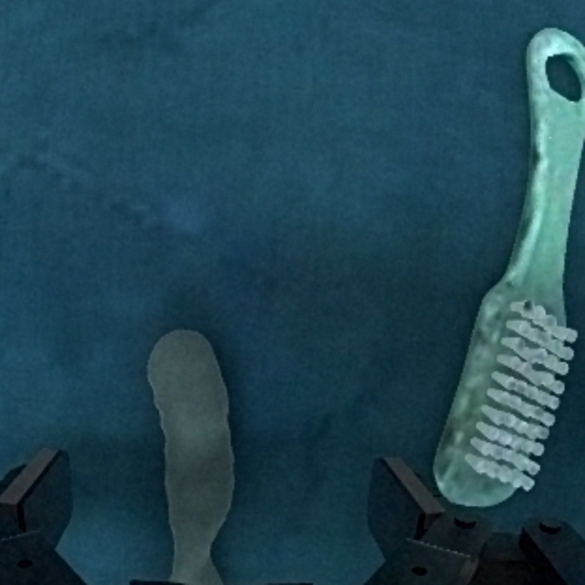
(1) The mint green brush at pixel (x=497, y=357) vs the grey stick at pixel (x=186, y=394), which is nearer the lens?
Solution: The grey stick.
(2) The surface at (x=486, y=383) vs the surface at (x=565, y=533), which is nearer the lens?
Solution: The surface at (x=565, y=533).
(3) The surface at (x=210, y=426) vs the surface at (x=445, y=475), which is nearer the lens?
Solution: The surface at (x=210, y=426).
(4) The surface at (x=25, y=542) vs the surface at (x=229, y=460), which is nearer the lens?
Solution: The surface at (x=25, y=542).
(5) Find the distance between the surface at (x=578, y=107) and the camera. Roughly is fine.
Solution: 16 centimeters.
